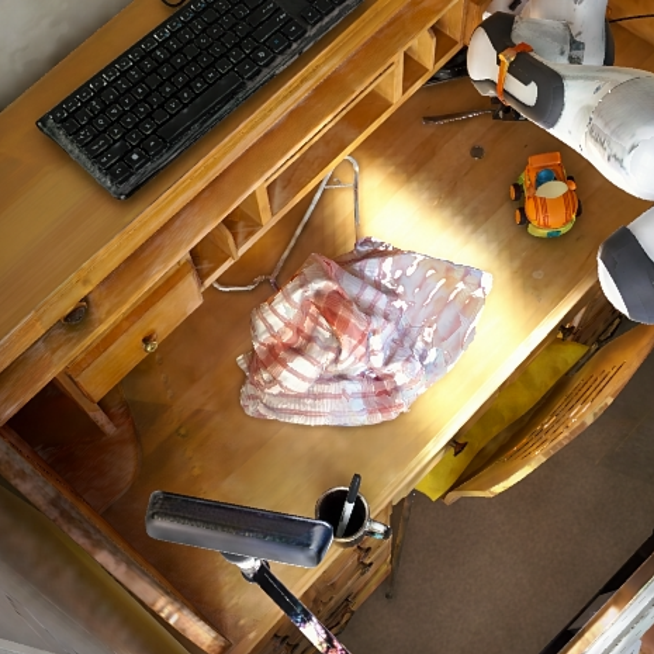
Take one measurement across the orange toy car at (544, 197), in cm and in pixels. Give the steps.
Physical size ≈ 12.7 cm
Edges: (535, 154), (554, 236)
Apparent size = √((554 − 535)² + (236 − 154)²) = 84 px
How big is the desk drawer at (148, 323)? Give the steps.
Physical size ≈ 20.3 cm
Edges: (78, 387), (196, 281)
Apparent size = √((196 − 78)² + (387 − 281)²) = 159 px
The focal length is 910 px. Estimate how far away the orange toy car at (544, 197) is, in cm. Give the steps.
Depth = focal length × physical size ÷ apparent size = 910 × 12.7 ÷ 84 = 137.6 cm
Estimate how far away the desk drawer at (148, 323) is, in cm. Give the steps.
Depth = focal length × physical size ÷ apparent size = 910 × 20.3 ÷ 159 = 116.2 cm
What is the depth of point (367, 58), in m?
1.082
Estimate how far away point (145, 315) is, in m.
1.139
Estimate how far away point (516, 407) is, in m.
1.597
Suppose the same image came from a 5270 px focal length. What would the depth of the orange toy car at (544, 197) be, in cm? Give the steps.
Depth = focal length × physical size ÷ apparent size = 5270 × 12.7 ÷ 84 = 796.8 cm
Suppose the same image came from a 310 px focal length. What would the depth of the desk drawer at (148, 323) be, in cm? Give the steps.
Depth = focal length × physical size ÷ apparent size = 310 × 20.3 ÷ 159 = 39.6 cm
